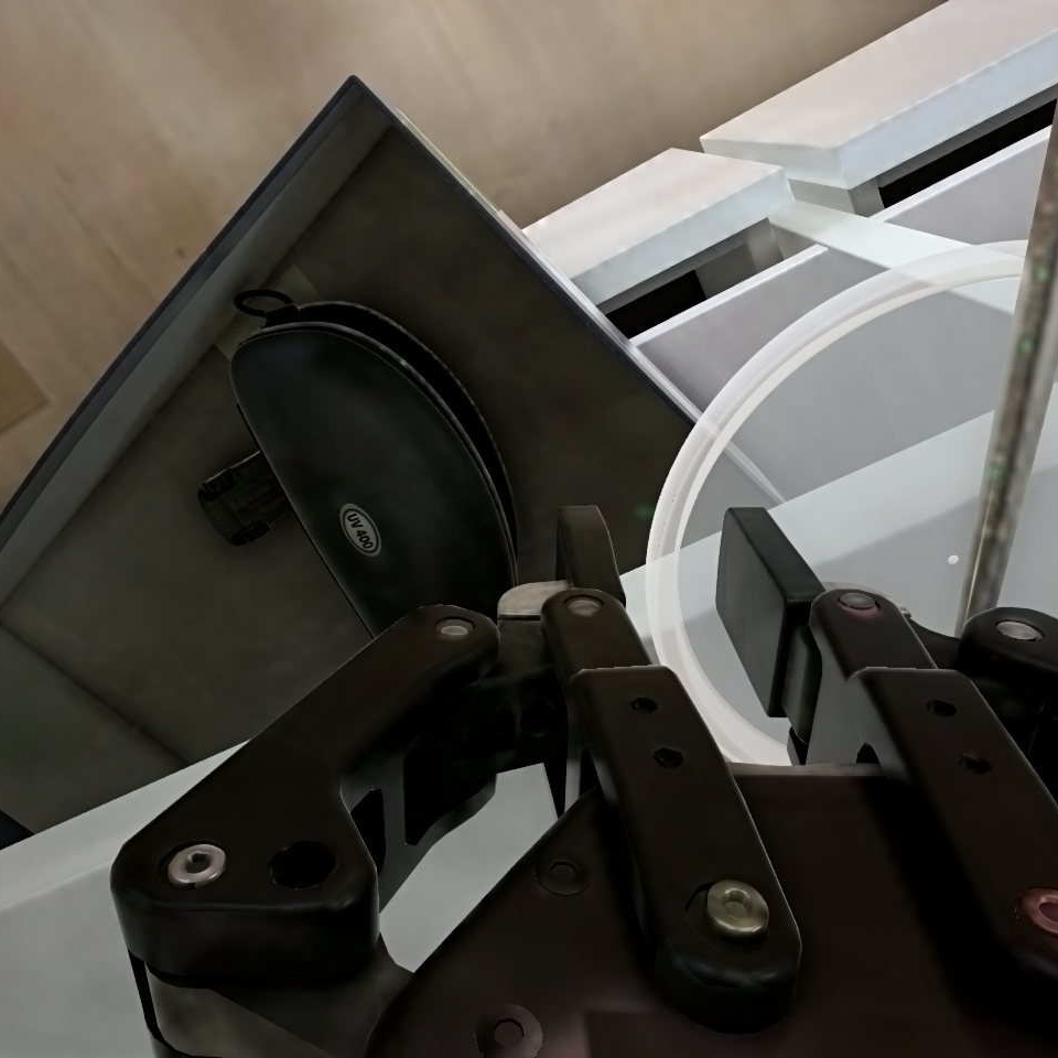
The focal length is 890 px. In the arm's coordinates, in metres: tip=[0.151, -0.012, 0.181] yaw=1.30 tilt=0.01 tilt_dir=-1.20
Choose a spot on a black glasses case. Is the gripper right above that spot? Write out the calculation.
Black glasses case: pixel (351, 418)
Spot straight below the gripper: (571, 320)
Offset right in the image ≈ -0.081 m
Offset up in the image ≈ -0.018 m
Image right, in the arm's axes = (cos(yaw), sin(yaw)) = (cos(1.30), sin(1.30)) = (0.267, 0.964)
Image up, in the arm's axes = (-sin(yaw), cos(yaw)) = (-0.964, 0.267)
Move = offset right × image right + offset up × image up = -0.081 × (0.267, 0.964) + (-0.018) × (-0.964, 0.267) = (-0.004, -0.083) m
Target = tip + move = (0.151, -0.012) + (-0.004, -0.083) = (0.147, -0.095) m
Length of the move = √((-0.004)² + (-0.083)²) = 0.083 m
Lined up (within 0.02 m)? 0.083 ≥ 0.02, so no
